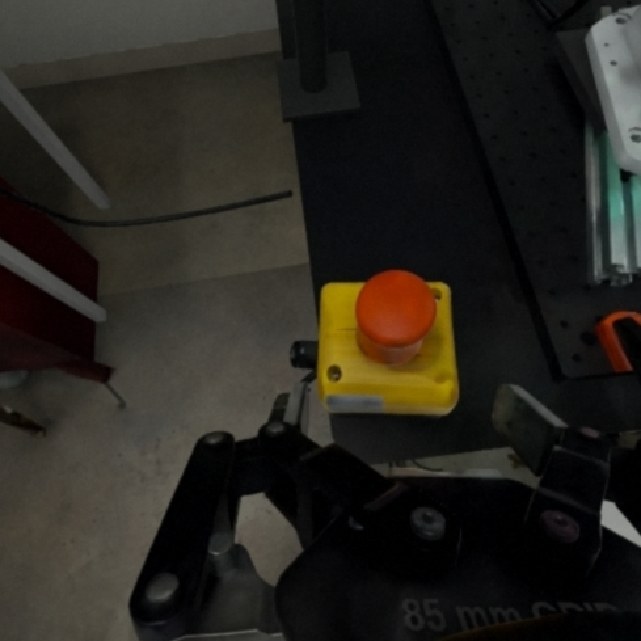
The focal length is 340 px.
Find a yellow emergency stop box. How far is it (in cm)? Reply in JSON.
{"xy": [358, 355], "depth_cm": 18.6}
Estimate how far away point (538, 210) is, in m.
0.267
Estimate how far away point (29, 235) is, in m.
0.908
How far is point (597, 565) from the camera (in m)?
0.068
